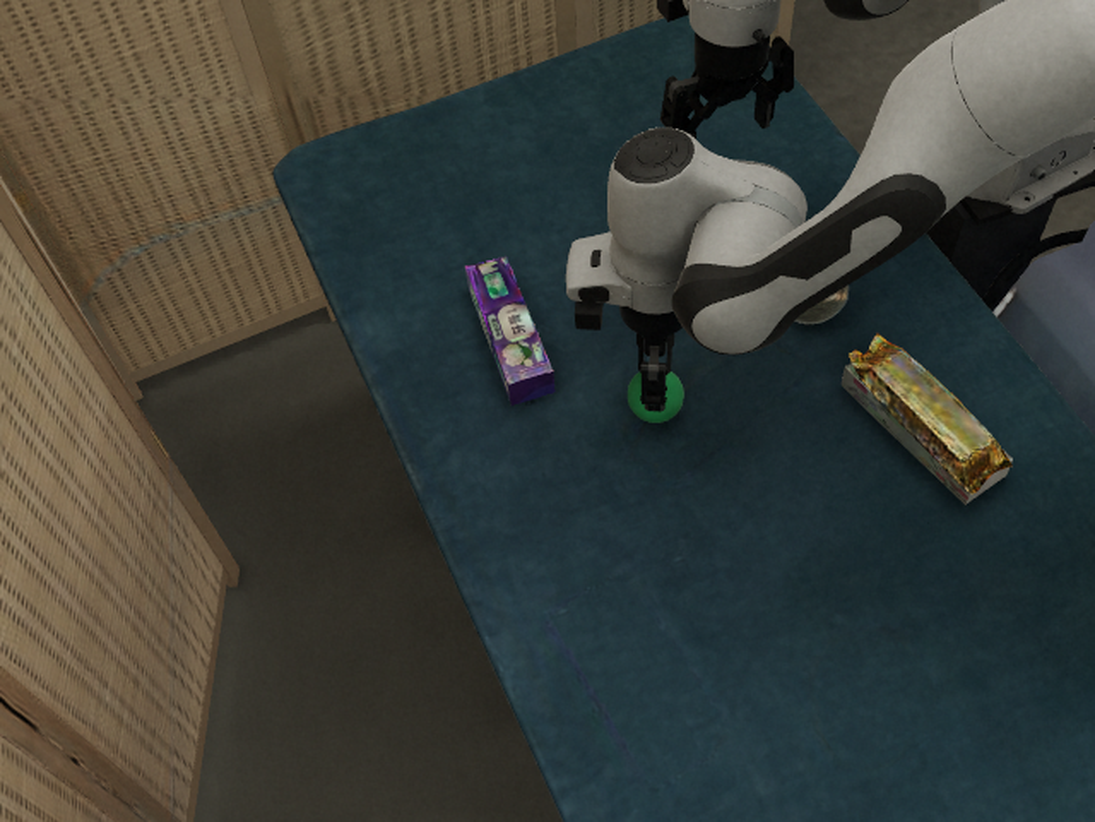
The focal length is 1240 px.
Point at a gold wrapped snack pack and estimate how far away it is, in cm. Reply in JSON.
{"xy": [888, 377], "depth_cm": 135.3}
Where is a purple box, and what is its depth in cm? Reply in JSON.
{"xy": [509, 333], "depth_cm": 144.2}
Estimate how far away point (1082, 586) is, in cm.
127.7
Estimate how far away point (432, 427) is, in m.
1.431
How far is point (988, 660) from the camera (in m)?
1.240
